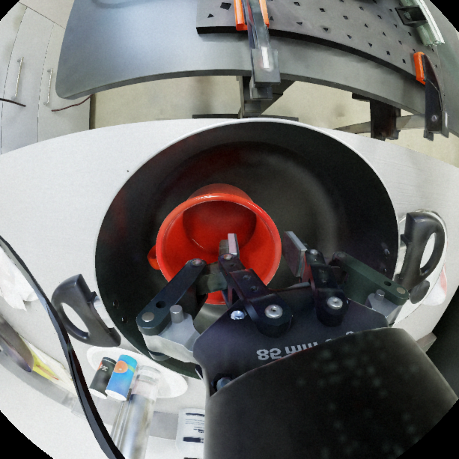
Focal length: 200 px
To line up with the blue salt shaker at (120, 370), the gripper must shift left.
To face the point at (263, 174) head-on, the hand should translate 0 inches to the right and 2 inches up.
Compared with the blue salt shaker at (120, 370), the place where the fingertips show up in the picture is higher.
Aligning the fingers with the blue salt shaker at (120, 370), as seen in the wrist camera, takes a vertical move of 11 inches down.
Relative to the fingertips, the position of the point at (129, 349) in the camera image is lower.
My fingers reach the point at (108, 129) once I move 6 inches to the left, 4 inches up and 2 inches forward.
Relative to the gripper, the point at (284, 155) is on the right.
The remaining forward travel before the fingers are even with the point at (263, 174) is 2 inches.
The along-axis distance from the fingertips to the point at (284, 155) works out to 2 inches.
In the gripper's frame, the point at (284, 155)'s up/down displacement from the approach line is 3 inches up.
